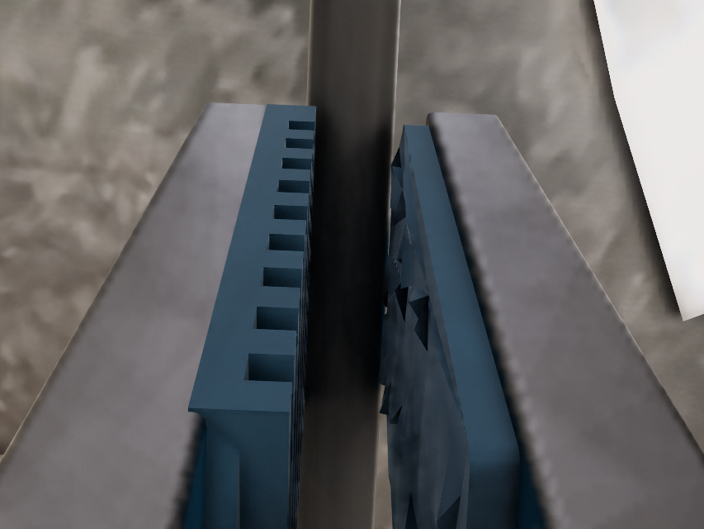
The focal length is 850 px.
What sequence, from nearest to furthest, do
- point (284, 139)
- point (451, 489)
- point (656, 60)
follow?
point (451, 489)
point (284, 139)
point (656, 60)

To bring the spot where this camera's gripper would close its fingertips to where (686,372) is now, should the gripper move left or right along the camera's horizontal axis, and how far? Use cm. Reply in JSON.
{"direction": "right", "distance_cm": 8.9}

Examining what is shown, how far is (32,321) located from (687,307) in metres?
0.172

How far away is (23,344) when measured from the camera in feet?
0.738

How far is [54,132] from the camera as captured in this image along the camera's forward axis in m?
0.219

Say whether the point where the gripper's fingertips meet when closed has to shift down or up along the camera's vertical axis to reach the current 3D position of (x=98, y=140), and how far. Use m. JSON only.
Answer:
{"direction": "up", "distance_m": 0.030}

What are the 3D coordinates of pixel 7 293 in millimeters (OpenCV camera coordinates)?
(-92, 8, 223)

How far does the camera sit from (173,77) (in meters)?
0.218

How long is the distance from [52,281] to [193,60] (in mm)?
69

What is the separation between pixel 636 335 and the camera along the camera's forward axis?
22.8 centimetres

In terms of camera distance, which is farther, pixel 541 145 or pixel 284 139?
pixel 541 145

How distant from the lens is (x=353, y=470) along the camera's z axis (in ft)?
0.240

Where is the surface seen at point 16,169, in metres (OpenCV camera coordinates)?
(-0.088, -0.025, 0.220)

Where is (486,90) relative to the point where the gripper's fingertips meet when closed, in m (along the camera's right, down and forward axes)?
(0.035, -0.043, 0.146)

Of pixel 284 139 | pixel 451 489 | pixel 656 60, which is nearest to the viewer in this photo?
pixel 451 489

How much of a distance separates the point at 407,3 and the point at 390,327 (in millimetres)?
168

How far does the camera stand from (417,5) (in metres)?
0.218

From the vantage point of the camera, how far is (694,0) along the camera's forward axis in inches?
8.42

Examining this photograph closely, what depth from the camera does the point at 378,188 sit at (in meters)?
0.071

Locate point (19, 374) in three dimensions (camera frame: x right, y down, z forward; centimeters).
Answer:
(-8.9, 2.9, 22.6)

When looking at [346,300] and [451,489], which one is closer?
[451,489]

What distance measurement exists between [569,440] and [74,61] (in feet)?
0.686

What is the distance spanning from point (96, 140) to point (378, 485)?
0.388 feet

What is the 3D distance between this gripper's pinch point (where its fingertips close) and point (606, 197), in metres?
0.165

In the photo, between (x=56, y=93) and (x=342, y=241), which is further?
(x=56, y=93)

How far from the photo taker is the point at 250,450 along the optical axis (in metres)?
0.034
